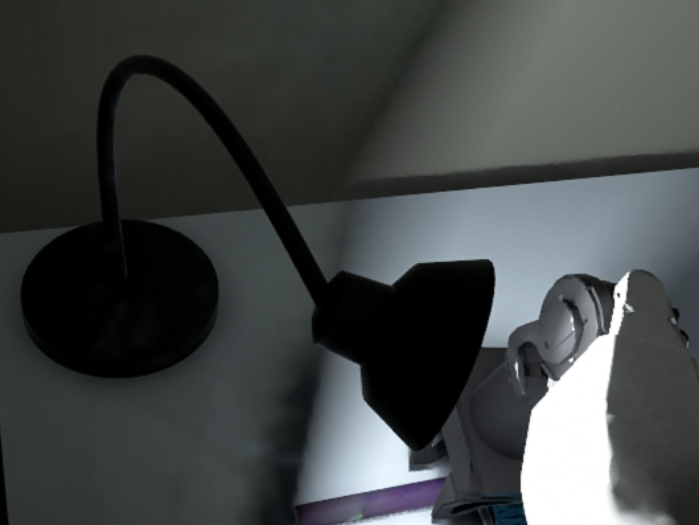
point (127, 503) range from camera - 2.16 m
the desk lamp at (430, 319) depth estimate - 1.81 m
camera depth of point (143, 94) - 2.33 m
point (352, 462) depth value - 2.18 m
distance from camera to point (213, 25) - 2.29 m
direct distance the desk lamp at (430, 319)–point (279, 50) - 0.55 m
